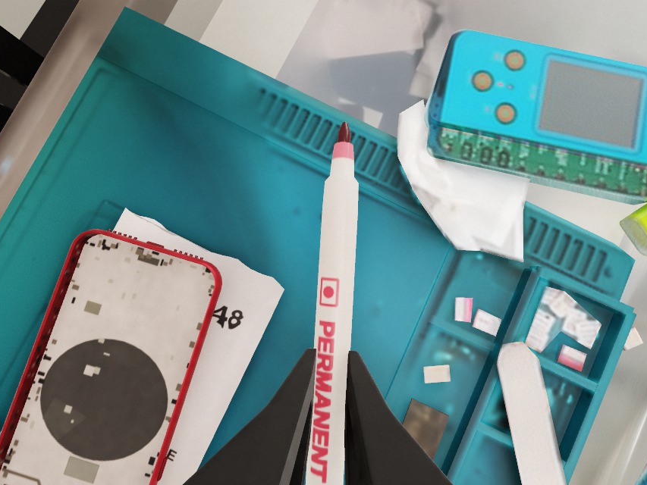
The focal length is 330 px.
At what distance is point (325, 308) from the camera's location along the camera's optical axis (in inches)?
4.12

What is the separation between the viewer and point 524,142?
159 mm

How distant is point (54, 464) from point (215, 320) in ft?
0.312

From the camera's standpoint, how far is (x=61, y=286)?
155 mm

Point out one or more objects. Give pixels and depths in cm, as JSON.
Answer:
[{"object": "long flat white strip", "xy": [534, 430], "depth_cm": 14.5}, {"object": "white crumpled tissue", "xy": [472, 211], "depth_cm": 15.3}, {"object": "white labels", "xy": [574, 326], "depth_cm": 15.5}]

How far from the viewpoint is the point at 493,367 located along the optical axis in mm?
151

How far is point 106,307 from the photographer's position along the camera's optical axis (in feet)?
0.519

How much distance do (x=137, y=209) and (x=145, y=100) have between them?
5.8cm

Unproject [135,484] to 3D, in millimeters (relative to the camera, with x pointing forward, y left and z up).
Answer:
(151, 85, -110)

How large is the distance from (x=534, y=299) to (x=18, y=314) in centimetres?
25.5

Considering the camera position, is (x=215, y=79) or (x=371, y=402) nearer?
(x=371, y=402)

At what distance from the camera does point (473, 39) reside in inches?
6.41

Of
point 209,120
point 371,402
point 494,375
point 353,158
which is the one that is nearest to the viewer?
point 371,402

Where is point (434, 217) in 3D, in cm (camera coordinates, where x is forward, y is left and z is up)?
(15.7, -5.4, 1.2)

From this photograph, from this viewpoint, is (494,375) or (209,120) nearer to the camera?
(494,375)

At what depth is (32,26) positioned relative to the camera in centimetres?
78.0

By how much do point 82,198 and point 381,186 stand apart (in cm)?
15.2

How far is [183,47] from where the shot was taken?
0.176 metres
